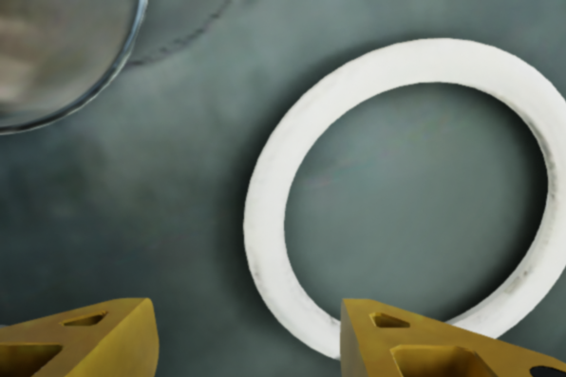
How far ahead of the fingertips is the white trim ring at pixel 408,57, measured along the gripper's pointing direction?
4.4 cm
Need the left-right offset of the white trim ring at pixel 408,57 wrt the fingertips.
right 3.4 cm
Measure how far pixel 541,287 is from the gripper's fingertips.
9.0 cm
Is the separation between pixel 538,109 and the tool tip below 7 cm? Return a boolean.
false
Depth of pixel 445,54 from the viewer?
11.7 cm
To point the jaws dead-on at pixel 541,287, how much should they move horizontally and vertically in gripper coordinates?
right 7.6 cm, then down 2.6 cm
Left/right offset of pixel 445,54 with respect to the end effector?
right 4.2 cm
